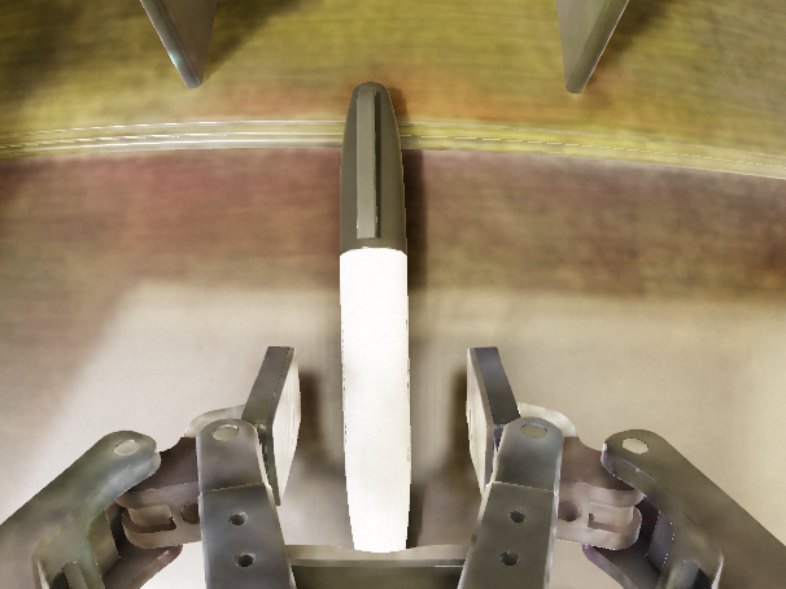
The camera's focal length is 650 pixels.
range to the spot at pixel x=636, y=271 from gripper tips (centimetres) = 8.5
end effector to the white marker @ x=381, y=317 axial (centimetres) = 0.6
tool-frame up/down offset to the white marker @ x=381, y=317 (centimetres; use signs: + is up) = 1.4
